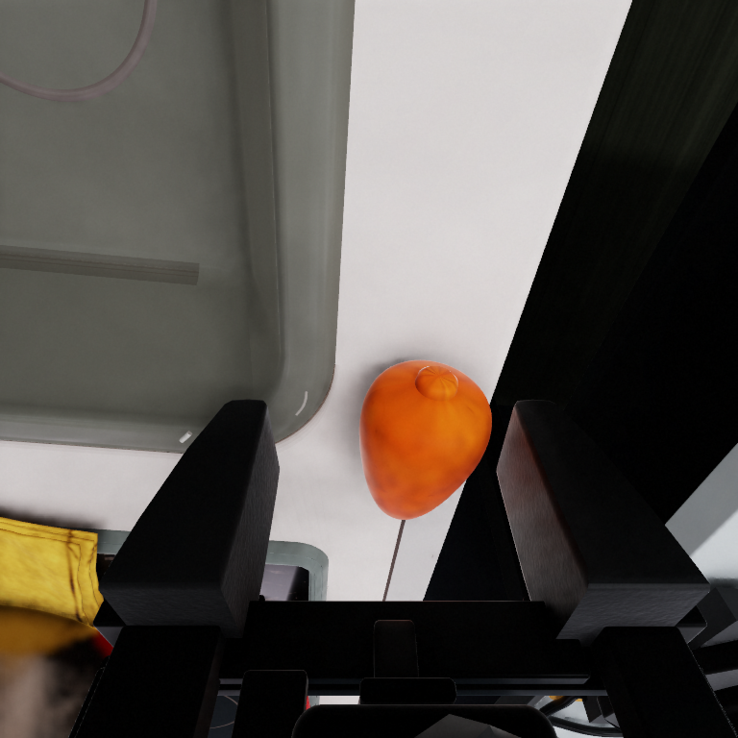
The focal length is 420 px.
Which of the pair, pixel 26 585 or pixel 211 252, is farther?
pixel 26 585

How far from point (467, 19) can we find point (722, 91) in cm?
65.8

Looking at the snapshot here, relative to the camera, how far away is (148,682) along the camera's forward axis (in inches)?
2.37

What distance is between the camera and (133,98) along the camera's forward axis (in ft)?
0.398

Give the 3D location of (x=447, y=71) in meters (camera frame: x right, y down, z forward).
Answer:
(0.014, -0.053, 0.076)

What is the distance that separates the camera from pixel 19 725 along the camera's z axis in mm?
147

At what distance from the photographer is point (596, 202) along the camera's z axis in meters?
0.586

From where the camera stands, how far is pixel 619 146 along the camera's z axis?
21.42 inches

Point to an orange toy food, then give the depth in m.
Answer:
(422, 429), 0.089 m

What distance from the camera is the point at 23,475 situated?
5.74 inches

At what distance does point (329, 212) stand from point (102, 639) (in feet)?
0.698

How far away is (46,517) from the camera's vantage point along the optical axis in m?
0.161

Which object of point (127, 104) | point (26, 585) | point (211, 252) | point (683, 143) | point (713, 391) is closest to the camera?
point (127, 104)

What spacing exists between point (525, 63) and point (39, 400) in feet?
0.499

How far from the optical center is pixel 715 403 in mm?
357

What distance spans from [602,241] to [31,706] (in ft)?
2.391

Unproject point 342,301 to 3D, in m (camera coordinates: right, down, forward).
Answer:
(-0.007, -0.017, 0.104)

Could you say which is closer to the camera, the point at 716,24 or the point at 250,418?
the point at 250,418
